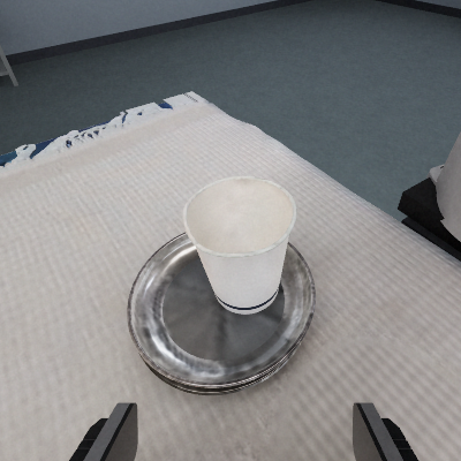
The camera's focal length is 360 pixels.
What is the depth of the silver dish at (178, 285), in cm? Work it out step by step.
Real span ≈ 13.6 cm
Edges: (128, 303), (311, 321)
Apparent span = sqrt((311 - 128)^2 + (321 - 303)^2) = 184 px
Distance = focal length * real span / apparent span = 360 * 13.6 / 184 = 26.6 cm
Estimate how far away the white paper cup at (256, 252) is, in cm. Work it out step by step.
Real span ≈ 9.4 cm
Edges: (222, 178), (276, 293)
Apparent span = sqrt((276 - 222)^2 + (293 - 178)^2) = 127 px
Distance = focal length * real span / apparent span = 360 * 9.4 / 127 = 26.6 cm
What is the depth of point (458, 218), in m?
0.347
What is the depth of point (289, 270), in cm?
29.4
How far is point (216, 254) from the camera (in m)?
0.206
